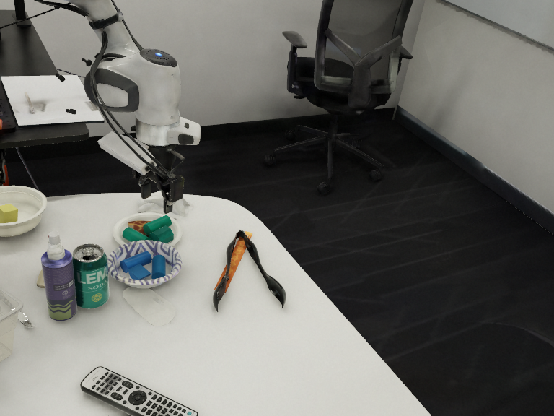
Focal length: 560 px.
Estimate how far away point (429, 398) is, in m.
2.01
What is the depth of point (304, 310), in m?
1.19
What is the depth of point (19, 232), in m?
1.20
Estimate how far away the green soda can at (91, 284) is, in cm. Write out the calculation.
Physical span ≈ 12.7 cm
Edge pixels: (88, 243), (94, 308)
Apparent span = √((94 − 88)² + (308 − 243)²) = 65 px
Depth = focal length × physical span ÷ apparent span = 560 × 12.7 ÷ 65 = 109.4 cm
